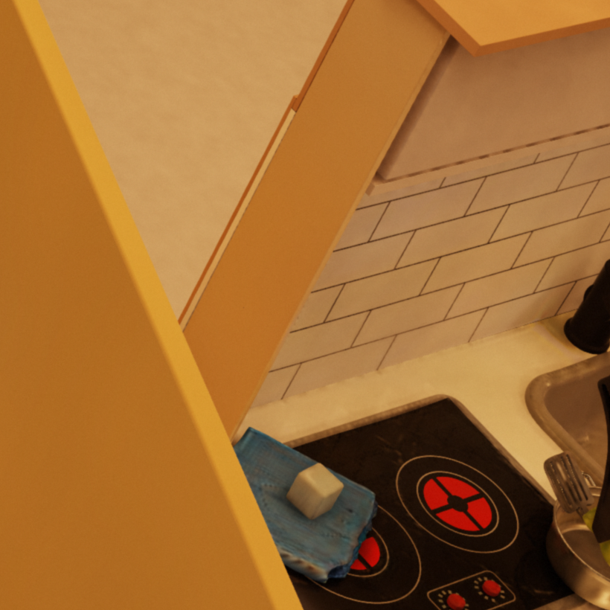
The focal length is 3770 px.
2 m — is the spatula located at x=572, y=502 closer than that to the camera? no
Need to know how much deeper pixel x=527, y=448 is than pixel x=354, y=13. 0.40 m
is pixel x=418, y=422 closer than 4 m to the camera yes
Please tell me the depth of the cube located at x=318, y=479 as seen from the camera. 2.47 m
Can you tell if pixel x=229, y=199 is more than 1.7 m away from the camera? yes
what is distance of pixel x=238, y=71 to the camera 4.16 m
